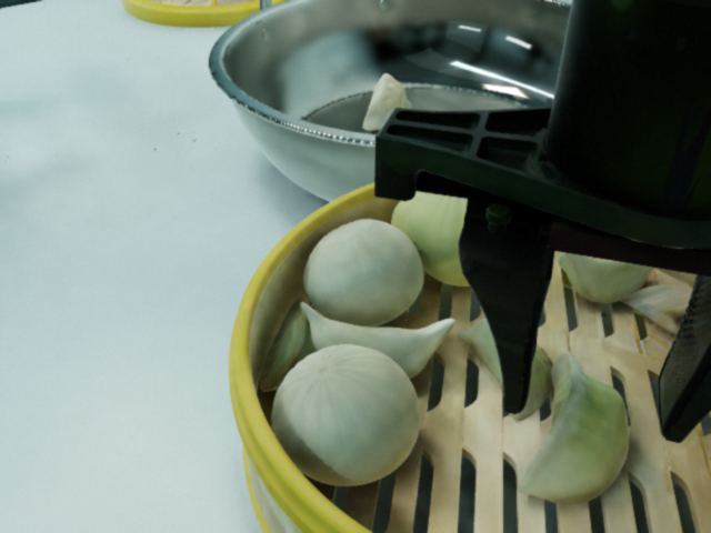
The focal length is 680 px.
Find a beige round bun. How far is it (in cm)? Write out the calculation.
Pixel: (377, 265)
Opposite edges: (339, 227), (387, 321)
Span in the image = √((387 - 339)² + (321 - 227)²) = 106 px
Actual span ≈ 4.4 cm
Distance = focal length · actual span / span in the image = 680 · 4.4 / 106 = 28.2 cm
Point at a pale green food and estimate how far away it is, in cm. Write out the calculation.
Pixel: (593, 405)
Opposite edges: (562, 504), (598, 380)
Span in the image = √((598 - 562)² + (504 - 380)²) = 129 px
Actual span ≈ 4.3 cm
Distance = focal length · actual span / span in the image = 680 · 4.3 / 129 = 22.7 cm
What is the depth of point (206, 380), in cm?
30.7
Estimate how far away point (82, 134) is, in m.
0.51
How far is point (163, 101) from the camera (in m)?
0.55
